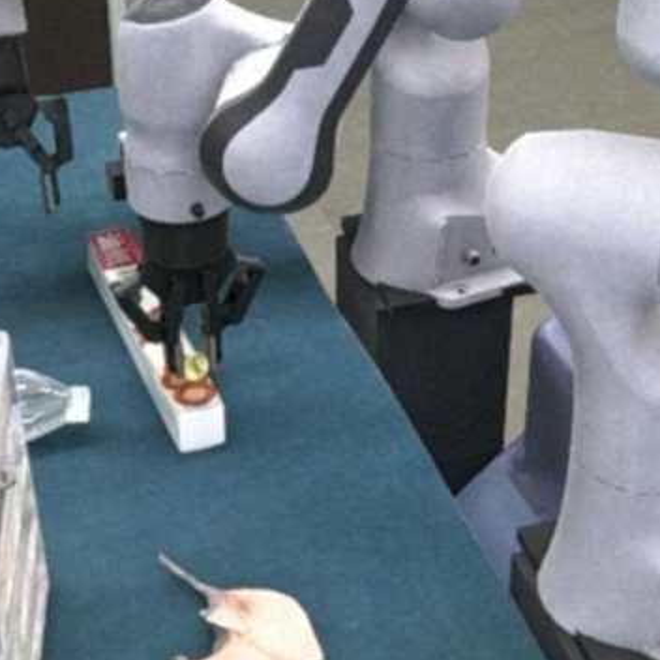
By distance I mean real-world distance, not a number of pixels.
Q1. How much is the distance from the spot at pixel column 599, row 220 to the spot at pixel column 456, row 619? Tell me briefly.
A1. Around 0.37m, point to point.

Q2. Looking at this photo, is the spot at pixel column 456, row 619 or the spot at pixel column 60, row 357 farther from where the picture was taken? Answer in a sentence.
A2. That's the spot at pixel column 60, row 357.

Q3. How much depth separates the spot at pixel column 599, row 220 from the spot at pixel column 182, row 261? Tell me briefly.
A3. Approximately 0.29m.

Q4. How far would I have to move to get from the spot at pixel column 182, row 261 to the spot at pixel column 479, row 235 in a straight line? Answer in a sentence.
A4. I'd say 0.37m.

